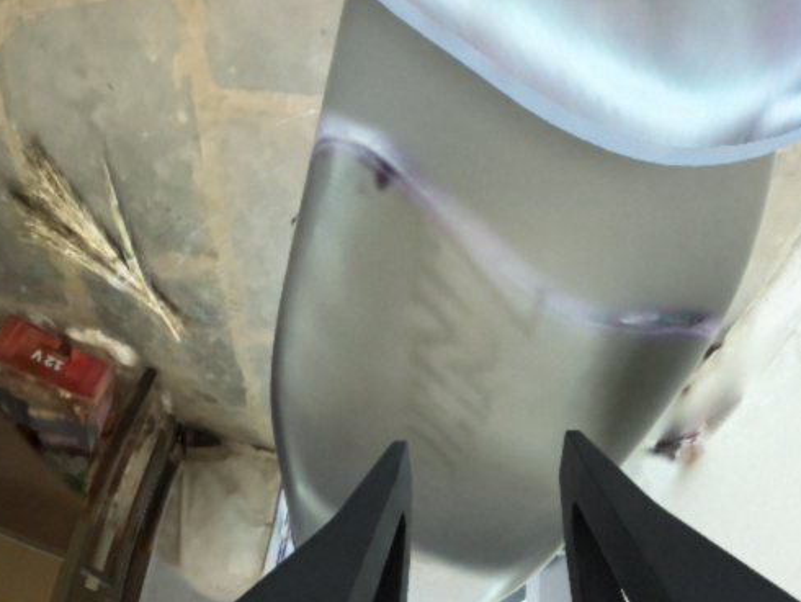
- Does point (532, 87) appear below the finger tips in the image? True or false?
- False.
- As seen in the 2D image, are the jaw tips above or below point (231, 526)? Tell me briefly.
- The jaw tips appear above point (231, 526) in the 2D image.
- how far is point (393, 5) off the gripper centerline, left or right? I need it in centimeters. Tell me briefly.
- Best guess: 2.4cm left.
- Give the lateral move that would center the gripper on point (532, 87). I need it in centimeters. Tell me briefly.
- Roughly 1.5cm right.
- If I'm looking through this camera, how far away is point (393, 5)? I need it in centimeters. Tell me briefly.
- Approximately 12.3cm.
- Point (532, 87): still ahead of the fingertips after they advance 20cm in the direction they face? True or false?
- false
